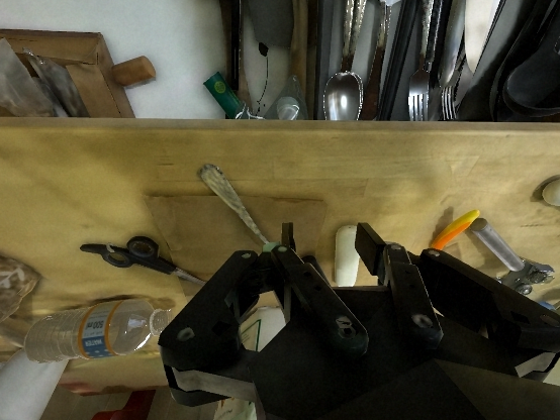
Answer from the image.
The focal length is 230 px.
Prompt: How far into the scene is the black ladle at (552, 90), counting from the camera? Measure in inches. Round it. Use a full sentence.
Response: The black ladle at (552, 90) is at a depth of 11 inches.

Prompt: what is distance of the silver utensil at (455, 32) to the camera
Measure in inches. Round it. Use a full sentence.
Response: Measured from the camera, the silver utensil at (455, 32) is 11 inches away.

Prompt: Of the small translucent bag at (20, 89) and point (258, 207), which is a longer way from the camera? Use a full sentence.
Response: Measured from the camera, the farther of the small translucent bag at (20, 89) and point (258, 207) is the small translucent bag at (20, 89).

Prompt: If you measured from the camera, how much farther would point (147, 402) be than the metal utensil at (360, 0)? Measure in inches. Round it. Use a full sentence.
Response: The additional distance from the camera to point (147, 402), beyond the metal utensil at (360, 0), is 12 inches.

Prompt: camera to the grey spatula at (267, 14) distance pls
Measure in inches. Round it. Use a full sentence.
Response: Relative to the camera, the grey spatula at (267, 14) sits at a depth of 11 inches.

